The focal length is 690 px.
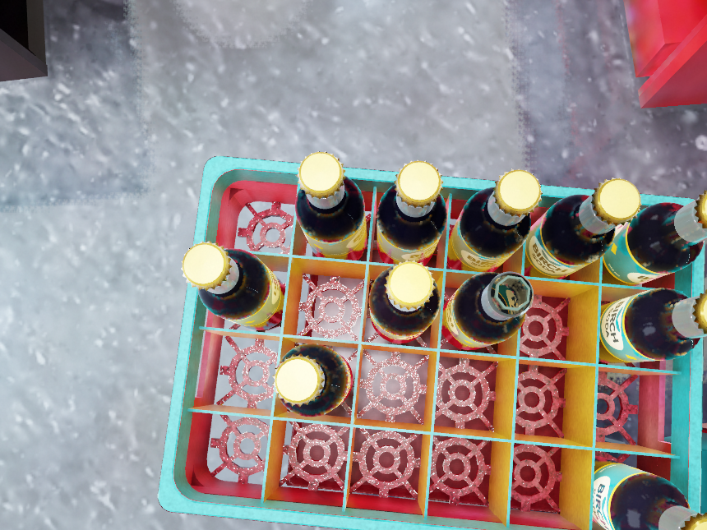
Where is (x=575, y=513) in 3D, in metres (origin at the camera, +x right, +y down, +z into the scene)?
(0.178, 0.199, 0.552)

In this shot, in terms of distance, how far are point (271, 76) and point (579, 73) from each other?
20.50 inches

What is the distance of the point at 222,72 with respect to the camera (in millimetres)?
1182

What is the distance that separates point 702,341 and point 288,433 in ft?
2.302

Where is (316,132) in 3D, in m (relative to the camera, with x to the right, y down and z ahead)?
(-0.062, -0.221, 1.159)

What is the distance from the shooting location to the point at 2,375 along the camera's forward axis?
1111mm

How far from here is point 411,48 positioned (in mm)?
1178

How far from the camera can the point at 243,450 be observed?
1.079 metres

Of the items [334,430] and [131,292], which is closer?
[334,430]

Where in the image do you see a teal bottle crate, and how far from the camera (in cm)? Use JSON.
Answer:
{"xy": [190, 451], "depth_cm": 55.9}

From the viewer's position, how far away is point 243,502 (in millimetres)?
522

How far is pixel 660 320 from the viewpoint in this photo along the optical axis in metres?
0.466

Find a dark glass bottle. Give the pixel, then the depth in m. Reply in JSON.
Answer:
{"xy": [412, 296], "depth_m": 0.415}

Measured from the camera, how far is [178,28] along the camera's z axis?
1198mm

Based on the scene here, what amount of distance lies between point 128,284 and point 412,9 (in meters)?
0.664

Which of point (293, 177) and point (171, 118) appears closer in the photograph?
point (293, 177)

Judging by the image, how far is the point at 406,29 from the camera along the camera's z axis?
1.184 metres

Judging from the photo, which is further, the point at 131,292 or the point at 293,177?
the point at 131,292

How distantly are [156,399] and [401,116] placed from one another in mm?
606
